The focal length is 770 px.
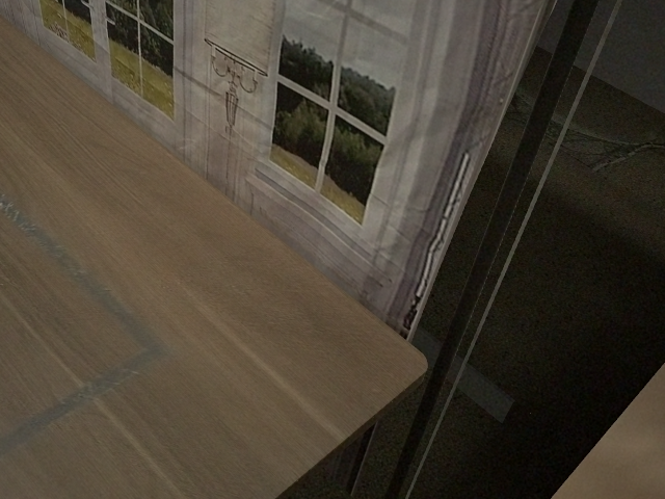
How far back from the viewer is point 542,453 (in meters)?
1.898

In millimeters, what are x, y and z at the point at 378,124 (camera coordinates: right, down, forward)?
(52, -142, 868)

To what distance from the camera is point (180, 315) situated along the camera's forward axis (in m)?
0.931

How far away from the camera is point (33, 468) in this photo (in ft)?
2.498

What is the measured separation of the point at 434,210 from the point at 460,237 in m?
1.617

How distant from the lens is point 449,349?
1.021 m

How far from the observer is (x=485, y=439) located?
6.246 feet

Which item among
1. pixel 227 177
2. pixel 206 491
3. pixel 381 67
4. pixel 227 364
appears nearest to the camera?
pixel 206 491

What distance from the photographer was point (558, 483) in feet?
6.045

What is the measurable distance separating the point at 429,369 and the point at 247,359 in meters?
1.208

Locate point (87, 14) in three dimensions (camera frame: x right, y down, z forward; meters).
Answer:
(-0.372, -0.358, 1.166)

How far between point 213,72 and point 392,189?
30.7 cm

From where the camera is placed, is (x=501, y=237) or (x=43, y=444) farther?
(x=501, y=237)

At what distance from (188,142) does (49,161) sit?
19.9 centimetres

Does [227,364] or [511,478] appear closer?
[227,364]

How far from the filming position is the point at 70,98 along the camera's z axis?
1218 millimetres

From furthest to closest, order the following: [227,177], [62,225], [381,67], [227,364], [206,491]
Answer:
1. [227,177]
2. [62,225]
3. [227,364]
4. [381,67]
5. [206,491]

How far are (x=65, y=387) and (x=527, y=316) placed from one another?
1.644 metres

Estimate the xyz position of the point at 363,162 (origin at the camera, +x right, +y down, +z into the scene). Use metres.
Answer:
(0.036, -0.103, 0.910)

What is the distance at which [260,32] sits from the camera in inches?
36.34

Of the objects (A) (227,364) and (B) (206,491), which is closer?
(B) (206,491)

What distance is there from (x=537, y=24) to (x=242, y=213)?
52.9 centimetres

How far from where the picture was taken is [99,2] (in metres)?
1.127
